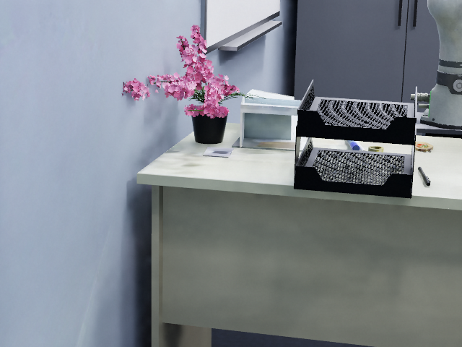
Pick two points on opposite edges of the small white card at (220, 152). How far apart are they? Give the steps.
Physical span ≈ 6.6 cm
Edge pixels: (205, 151), (231, 153)
Apparent span = √((231 - 205)² + (153 - 151)²) = 26 px
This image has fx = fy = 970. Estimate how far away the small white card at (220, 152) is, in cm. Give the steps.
Distance from the camera = focal length × physical span / apparent span = 970 × 6.6 / 26 = 246.2 cm
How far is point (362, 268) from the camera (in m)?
2.180
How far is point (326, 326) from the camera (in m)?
2.234
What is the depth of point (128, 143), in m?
2.184
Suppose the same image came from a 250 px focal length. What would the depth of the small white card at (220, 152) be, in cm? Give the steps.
Distance from the camera = focal length × physical span / apparent span = 250 × 6.6 / 26 = 63.5 cm
